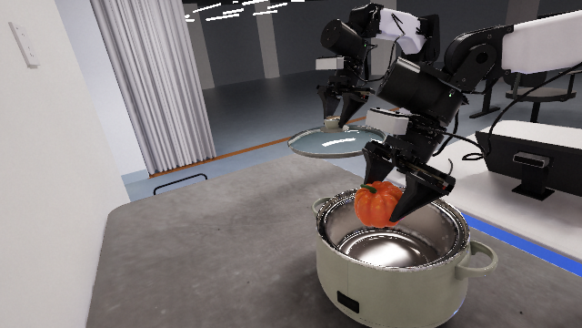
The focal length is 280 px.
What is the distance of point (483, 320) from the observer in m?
0.424

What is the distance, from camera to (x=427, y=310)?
1.244 ft

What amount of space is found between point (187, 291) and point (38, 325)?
224 mm

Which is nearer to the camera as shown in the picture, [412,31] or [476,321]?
[476,321]

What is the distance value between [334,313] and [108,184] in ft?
3.362

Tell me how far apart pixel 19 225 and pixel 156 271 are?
0.276 meters

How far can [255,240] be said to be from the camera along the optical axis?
0.678 metres

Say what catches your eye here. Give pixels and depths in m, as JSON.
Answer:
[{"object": "orange pumpkin", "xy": [371, 202], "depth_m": 0.410}]

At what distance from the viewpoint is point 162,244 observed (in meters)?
0.707

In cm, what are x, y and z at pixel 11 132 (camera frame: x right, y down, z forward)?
(-46.6, -5.2, 46.5)

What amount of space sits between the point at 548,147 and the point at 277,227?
639mm

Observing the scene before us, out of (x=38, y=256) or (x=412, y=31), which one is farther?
(x=412, y=31)

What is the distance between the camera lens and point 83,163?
0.833 metres

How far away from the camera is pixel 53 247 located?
48.5 centimetres

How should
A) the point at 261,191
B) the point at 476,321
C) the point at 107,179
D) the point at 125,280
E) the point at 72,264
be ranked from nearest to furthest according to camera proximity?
1. the point at 476,321
2. the point at 72,264
3. the point at 125,280
4. the point at 261,191
5. the point at 107,179

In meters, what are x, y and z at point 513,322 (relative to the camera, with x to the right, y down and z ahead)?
(0.331, 0.236, 0.415)

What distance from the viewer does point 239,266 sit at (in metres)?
0.599

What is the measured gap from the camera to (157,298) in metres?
0.543
